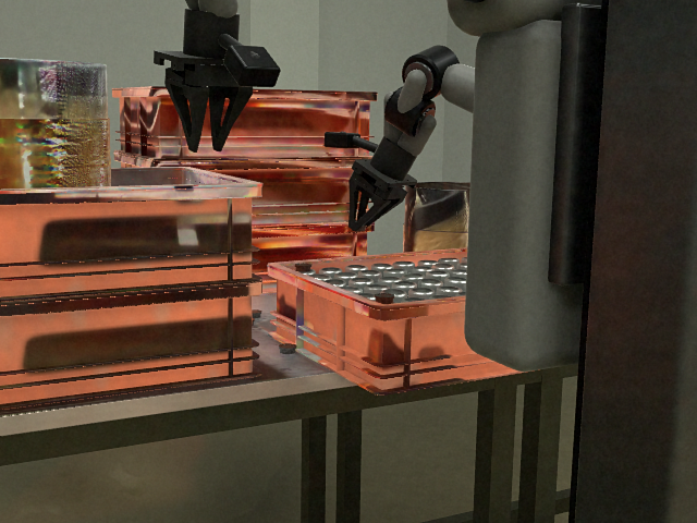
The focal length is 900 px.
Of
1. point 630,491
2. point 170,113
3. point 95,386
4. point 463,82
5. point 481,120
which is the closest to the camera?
point 630,491

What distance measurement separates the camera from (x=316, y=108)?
1.526 meters

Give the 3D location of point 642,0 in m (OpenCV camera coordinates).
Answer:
(0.208, -0.184, 0.634)

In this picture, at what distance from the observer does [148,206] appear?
98.6 cm

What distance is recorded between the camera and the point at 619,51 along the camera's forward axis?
2.156ft

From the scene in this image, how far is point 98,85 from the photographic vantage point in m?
1.028

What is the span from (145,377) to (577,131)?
566mm

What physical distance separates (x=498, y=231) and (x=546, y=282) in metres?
0.058

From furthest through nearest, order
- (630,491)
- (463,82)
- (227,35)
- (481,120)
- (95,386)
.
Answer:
(463,82)
(95,386)
(227,35)
(481,120)
(630,491)

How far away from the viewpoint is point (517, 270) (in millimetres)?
729

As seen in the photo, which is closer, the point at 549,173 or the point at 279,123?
the point at 549,173

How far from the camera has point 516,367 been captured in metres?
0.748

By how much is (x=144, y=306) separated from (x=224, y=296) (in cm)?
9.1

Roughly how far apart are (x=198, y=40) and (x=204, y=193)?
0.173 m

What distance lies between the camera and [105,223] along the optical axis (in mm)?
967

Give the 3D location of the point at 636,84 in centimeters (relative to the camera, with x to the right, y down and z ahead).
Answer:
(20.7, -12.7, 64.4)

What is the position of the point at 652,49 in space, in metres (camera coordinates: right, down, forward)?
(0.213, -0.148, 0.628)

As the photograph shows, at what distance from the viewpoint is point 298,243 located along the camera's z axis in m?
1.550

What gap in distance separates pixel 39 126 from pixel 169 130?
0.460 metres

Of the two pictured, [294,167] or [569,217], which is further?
[294,167]

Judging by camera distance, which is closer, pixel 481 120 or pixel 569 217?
pixel 569 217

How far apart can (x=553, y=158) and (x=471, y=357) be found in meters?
0.410

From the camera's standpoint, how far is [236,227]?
1037mm
